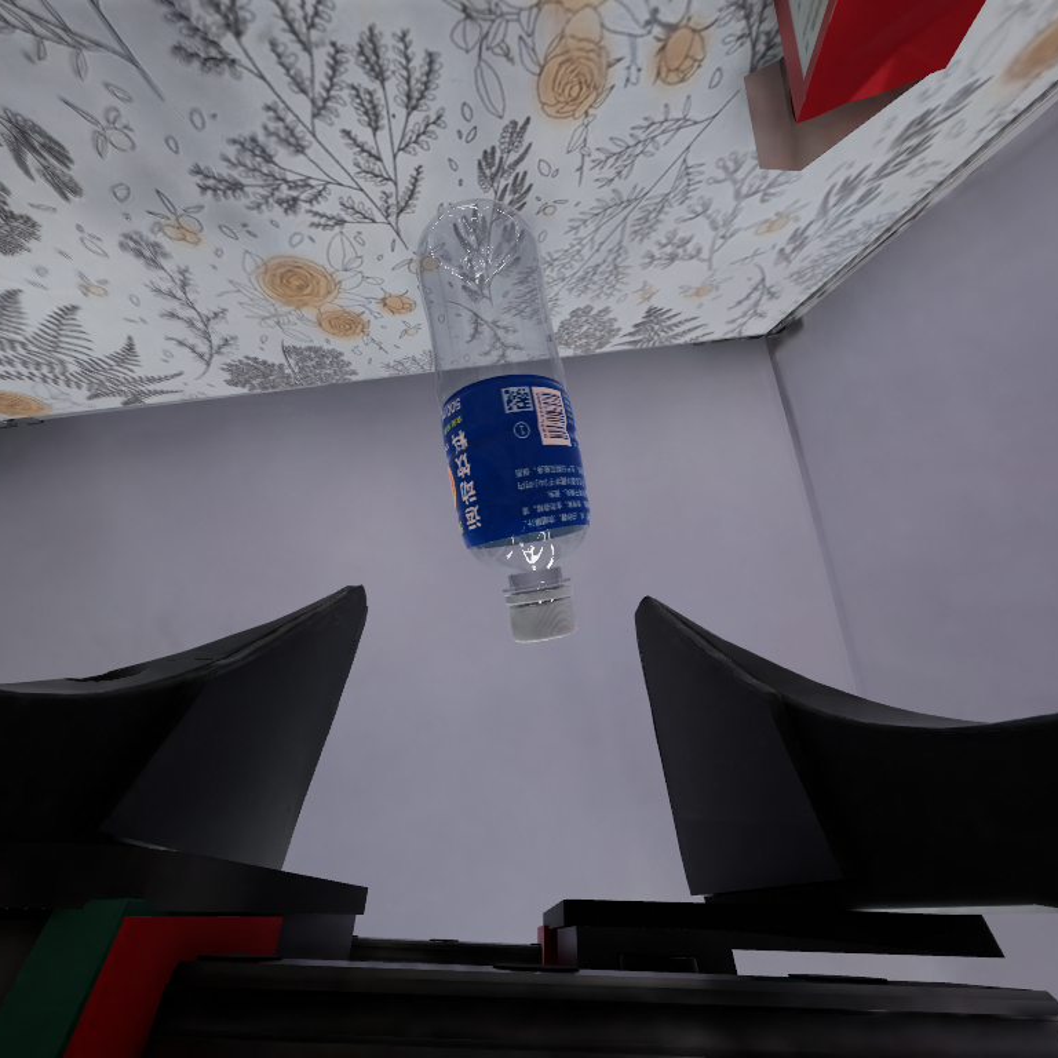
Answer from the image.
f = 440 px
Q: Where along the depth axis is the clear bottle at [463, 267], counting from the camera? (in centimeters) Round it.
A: 20 cm
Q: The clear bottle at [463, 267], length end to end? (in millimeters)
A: 182 mm
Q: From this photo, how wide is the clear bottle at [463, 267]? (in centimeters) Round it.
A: 6 cm
